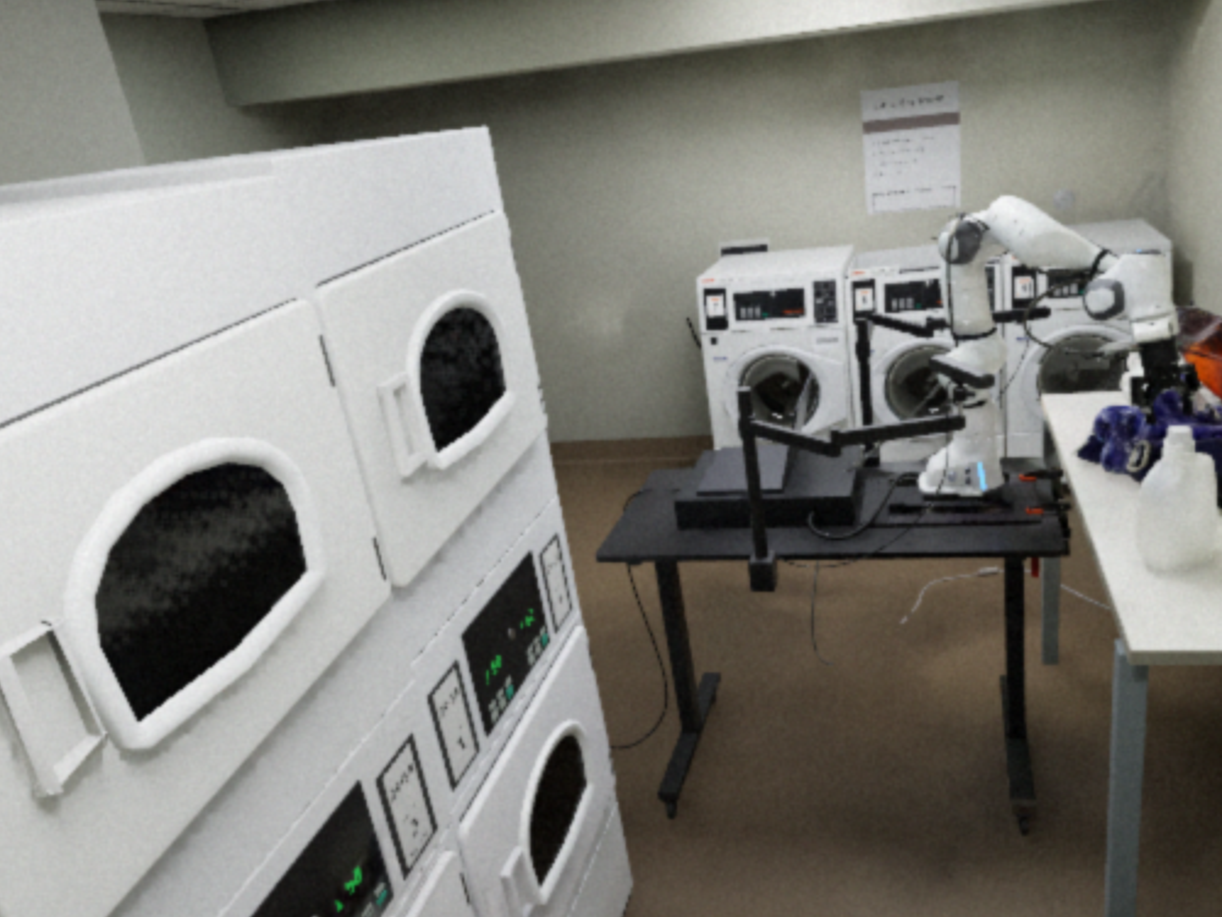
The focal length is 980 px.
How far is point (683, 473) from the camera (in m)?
3.066
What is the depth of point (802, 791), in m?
2.922
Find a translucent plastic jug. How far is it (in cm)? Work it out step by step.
Location: (1176, 541)
Endpoints: (1176, 445), (1176, 569)
Apparent span = 569 − 445 = 124 px
Physical span ≈ 26.3 cm
Distance = focal length × physical span ÷ apparent span = 980 × 26.3 ÷ 124 = 207.9 cm
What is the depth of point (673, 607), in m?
2.910
